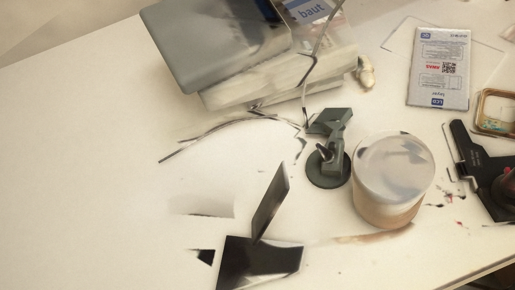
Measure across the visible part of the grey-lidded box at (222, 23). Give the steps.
Actual size ~ 18.0 cm
Edges: (160, 53), (271, 1)
Size in the image = sqrt((271 - 160)**2 + (53 - 1)**2) = 123 px
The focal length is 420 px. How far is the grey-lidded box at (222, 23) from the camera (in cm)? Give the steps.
Distance = focal length * actual size / size in the image = 420 * 18.0 / 123 = 61.5 cm
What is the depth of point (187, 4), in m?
0.65
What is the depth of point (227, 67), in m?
0.58
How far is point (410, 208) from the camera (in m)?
0.50
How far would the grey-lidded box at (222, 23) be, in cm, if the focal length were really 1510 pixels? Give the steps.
Distance = focal length * actual size / size in the image = 1510 * 18.0 / 123 = 221.0 cm
